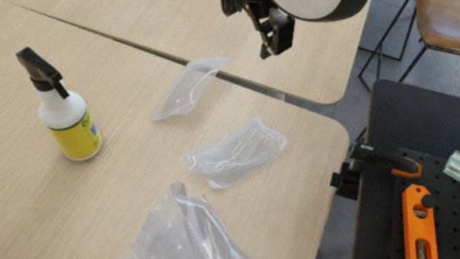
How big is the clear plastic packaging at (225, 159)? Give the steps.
Real size ≈ 16.5 cm
Edge pixels: (197, 174), (277, 133)
Size in the image = √((277 - 197)² + (174 - 133)²) = 90 px
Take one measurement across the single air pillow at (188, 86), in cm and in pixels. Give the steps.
Real size ≈ 16.2 cm
Edge pixels: (160, 119), (215, 57)
Size in the image = √((215 - 160)² + (119 - 57)²) = 83 px
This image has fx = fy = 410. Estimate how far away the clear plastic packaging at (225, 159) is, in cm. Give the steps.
Depth = focal length × real size / size in the image = 410 × 16.5 / 90 = 75.2 cm
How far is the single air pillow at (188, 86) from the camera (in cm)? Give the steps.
Depth = focal length × real size / size in the image = 410 × 16.2 / 83 = 80.0 cm
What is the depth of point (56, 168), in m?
0.718
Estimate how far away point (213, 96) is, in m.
0.837
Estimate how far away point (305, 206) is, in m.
0.718
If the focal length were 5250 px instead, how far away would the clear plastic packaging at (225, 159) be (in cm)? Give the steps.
Depth = focal length × real size / size in the image = 5250 × 16.5 / 90 = 962.5 cm
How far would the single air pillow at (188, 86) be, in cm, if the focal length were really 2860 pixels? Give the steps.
Depth = focal length × real size / size in the image = 2860 × 16.2 / 83 = 558.2 cm
